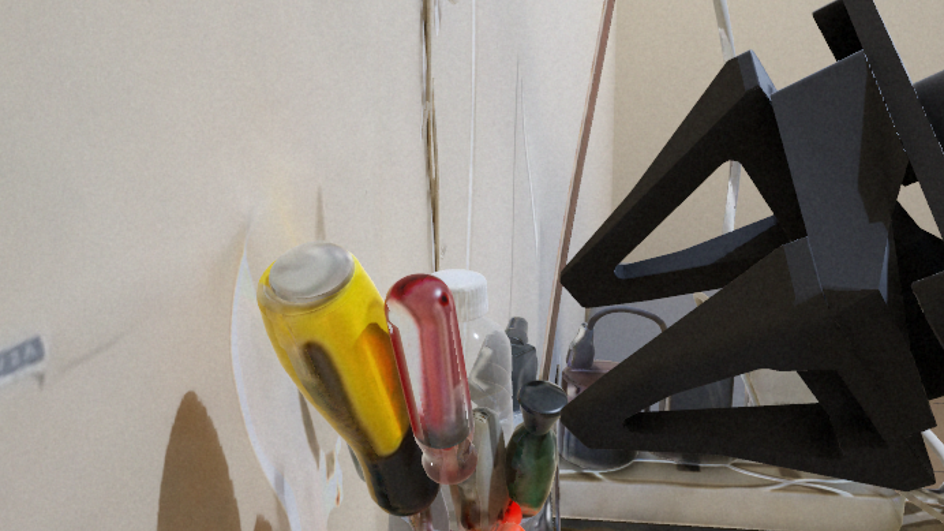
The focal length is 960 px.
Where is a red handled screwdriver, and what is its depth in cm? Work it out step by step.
Location: (434, 403)
Opposite edges: (406, 409), (470, 398)
Size in pixels = √((470 − 406)² + (409 − 398)²) = 65 px
Real size ≈ 2.0 cm
Depth = focal length × real size / size in pixels = 960 × 2.0 / 65 = 29.5 cm
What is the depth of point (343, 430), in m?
0.297
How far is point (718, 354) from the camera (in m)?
0.196
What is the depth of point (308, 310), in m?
0.260
